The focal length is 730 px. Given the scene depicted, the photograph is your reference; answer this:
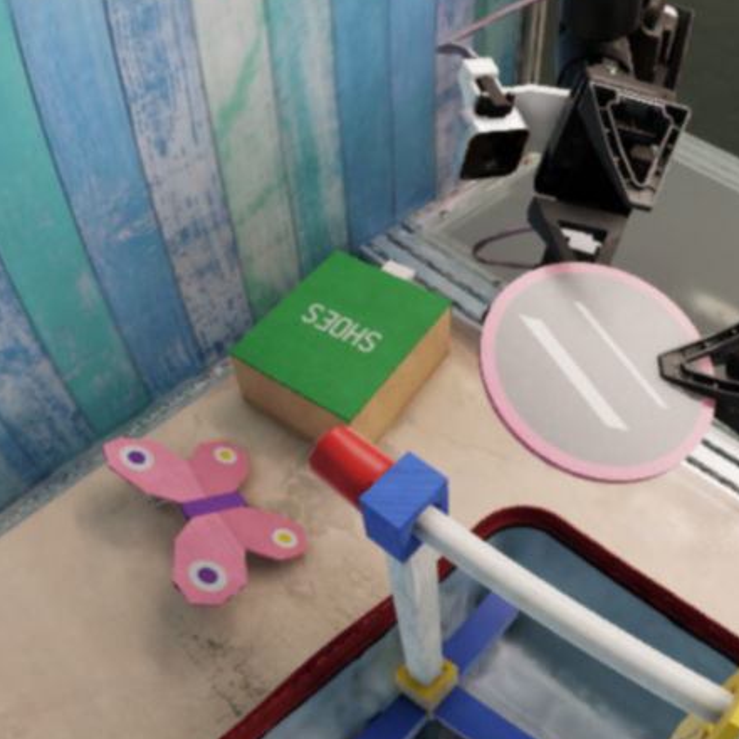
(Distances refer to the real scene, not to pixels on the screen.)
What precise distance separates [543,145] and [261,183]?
16.10 inches

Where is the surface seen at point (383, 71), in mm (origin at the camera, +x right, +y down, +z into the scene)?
(9, -344, 805)

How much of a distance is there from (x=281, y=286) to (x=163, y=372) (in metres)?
0.182

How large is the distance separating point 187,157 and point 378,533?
50.7 centimetres

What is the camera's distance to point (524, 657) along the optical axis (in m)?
0.601

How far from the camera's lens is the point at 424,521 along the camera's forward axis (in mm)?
306

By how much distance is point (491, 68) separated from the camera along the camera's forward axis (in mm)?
419

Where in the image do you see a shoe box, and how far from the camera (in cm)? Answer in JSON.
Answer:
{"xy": [358, 328], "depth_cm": 76.0}

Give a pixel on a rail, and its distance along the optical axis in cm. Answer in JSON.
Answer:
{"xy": [652, 664], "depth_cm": 25.4}

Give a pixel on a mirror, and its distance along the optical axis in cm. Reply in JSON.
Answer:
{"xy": [602, 378], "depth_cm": 35.6}

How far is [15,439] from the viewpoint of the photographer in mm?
748

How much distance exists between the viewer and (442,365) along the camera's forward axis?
829 millimetres

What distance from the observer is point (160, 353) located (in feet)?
2.724

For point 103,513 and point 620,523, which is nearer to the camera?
point 620,523

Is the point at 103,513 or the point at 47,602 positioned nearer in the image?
the point at 47,602

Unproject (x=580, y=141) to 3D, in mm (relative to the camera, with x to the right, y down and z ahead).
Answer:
(126, -138, 415)

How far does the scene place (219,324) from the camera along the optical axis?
0.871m

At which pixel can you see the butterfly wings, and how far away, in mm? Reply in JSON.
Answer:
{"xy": [214, 511], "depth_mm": 681}

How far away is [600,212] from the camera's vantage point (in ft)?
1.508

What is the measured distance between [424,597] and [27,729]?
461 mm
